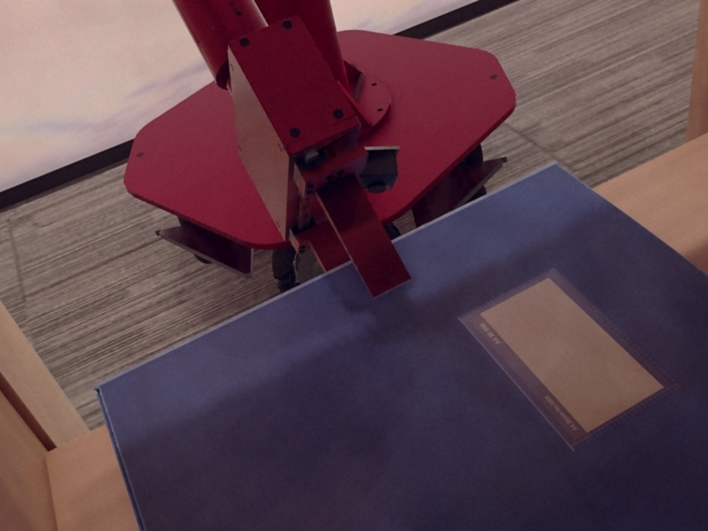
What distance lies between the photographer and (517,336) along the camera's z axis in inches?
15.44

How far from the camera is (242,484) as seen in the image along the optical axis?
35.6 cm

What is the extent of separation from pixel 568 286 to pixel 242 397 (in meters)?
0.19

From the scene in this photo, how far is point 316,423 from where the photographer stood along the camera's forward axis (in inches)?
14.69

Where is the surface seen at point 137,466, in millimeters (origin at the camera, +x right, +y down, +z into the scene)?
(-108, 100, 370)

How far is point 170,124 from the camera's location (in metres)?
1.28

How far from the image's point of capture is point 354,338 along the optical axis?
40.8cm

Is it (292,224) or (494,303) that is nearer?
(494,303)

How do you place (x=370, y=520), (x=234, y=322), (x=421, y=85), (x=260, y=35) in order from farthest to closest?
(x=421, y=85) → (x=234, y=322) → (x=260, y=35) → (x=370, y=520)

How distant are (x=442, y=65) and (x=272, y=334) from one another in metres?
0.93

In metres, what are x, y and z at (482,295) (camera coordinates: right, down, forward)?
(0.071, 0.016, 0.416)

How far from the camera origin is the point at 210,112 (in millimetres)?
1282

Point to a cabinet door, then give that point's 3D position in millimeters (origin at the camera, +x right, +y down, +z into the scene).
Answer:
[19,363], at (-266, 78, 595)

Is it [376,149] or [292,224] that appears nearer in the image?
[376,149]

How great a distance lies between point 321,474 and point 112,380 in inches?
5.36

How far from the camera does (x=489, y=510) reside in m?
0.33

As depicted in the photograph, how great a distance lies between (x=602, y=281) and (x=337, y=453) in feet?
0.57

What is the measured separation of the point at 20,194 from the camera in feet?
5.48
